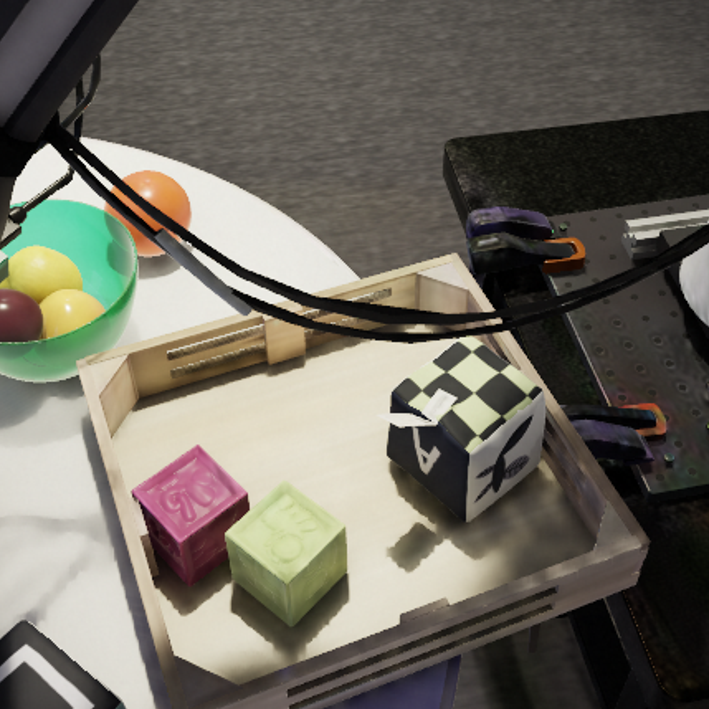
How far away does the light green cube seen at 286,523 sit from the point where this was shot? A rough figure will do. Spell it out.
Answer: Sixty-six centimetres
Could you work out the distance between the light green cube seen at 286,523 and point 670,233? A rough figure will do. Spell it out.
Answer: Forty-four centimetres
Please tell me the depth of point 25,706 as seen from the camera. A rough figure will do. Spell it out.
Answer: Fifty-six centimetres
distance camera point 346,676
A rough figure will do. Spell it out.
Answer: Sixty-three centimetres
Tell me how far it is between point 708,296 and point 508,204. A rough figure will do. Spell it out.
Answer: Twenty-five centimetres
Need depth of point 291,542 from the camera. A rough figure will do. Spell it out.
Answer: Sixty-five centimetres
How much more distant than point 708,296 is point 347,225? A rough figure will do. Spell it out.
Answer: One hundred sixty-nine centimetres
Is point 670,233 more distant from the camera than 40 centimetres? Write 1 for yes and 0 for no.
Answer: 1
